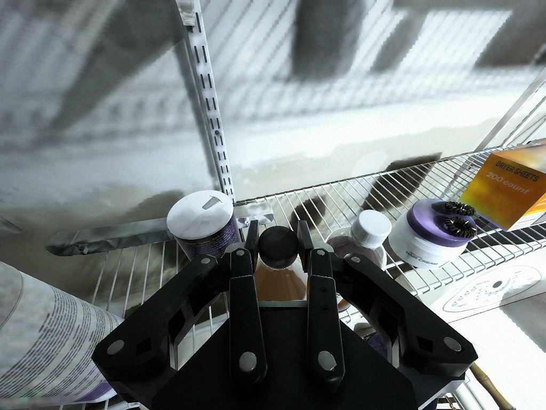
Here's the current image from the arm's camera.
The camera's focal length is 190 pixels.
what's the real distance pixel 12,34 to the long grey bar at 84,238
Roughly 28.9 centimeters.
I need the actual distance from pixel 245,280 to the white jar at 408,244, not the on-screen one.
Roughly 34.5 centimeters.
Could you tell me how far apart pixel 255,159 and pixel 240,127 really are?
Roughly 7.9 centimeters.
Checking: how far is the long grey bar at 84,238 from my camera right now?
Roughly 35.0 centimeters.
